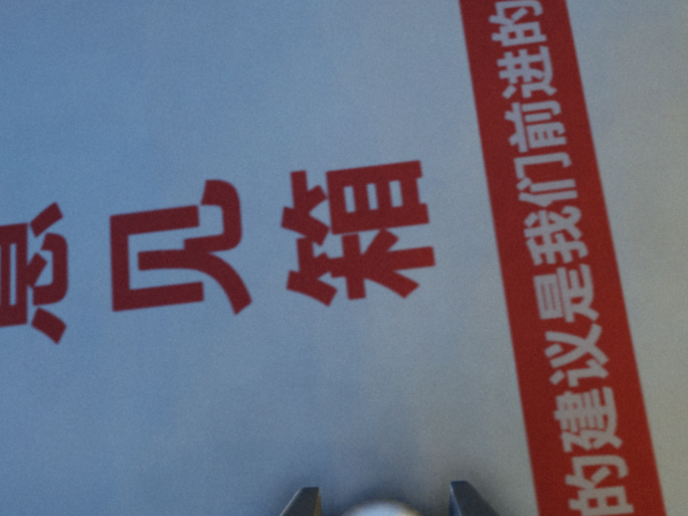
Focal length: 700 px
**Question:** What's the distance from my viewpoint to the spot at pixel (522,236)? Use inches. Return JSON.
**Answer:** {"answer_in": 5.1}

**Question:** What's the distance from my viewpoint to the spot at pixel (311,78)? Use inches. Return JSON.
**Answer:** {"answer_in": 5.6}

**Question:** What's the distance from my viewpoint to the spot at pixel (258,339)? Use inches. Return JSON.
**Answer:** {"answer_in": 5.1}

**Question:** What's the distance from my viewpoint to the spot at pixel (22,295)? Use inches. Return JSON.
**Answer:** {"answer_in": 5.4}

